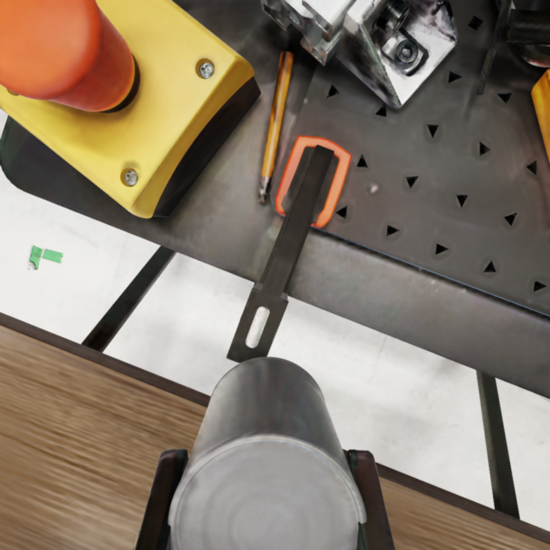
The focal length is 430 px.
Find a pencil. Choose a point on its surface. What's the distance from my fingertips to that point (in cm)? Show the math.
Where the fingertips would meet: pixel (268, 465), depth ≈ 11.5 cm
Pencil: pixel (274, 123), depth ≈ 20.9 cm
Forward = object depth - fingertip depth = 20.9 - 11.5 = 9.4 cm
Right of the fingertips ≈ 0.2 cm
Down from the fingertips ≈ -12.5 cm
Distance = √(forward² + right² + down²) = √(9.4² + 0.2² + (-12.5)²) = 15.6 cm
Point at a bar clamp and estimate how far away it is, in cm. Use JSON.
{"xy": [313, 174], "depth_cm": 18.6}
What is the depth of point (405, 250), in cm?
20.7
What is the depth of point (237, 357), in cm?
18.2
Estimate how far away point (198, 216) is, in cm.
22.1
